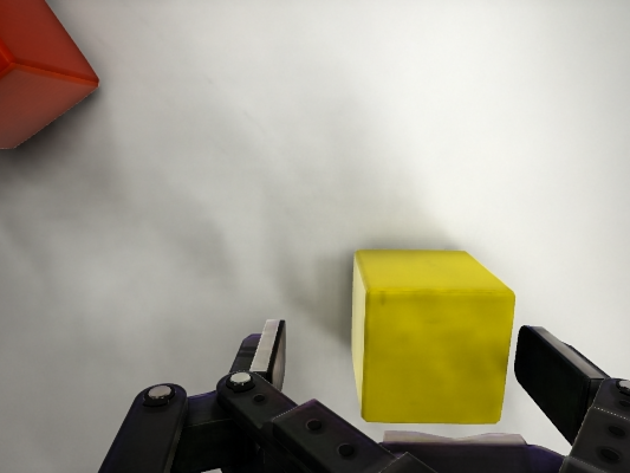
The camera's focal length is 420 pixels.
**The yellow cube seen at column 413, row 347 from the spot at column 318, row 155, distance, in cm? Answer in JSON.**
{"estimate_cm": 8.4}

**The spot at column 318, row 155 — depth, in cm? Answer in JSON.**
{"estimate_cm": 17.2}

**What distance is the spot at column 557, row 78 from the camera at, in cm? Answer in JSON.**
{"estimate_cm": 16.1}

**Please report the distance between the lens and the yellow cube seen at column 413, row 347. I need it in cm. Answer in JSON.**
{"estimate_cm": 13.7}

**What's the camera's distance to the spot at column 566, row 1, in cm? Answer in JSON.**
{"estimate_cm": 15.5}

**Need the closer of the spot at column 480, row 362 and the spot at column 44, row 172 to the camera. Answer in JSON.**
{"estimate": "spot at column 480, row 362"}

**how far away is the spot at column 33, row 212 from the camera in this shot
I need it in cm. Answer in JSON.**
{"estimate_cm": 18.4}

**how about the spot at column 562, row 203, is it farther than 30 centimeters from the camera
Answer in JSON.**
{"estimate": false}

